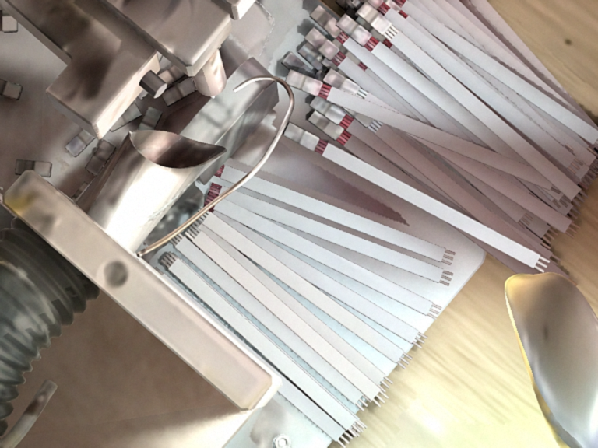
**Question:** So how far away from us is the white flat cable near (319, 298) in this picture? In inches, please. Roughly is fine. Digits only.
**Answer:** 19

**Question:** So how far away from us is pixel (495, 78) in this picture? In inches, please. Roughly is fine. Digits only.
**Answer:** 19

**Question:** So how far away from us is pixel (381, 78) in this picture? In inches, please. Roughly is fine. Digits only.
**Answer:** 19

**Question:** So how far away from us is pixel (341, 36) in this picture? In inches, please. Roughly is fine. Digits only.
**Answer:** 19

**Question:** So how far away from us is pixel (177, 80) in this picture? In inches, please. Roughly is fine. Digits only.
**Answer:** 20

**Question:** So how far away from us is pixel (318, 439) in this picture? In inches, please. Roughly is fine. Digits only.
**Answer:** 19

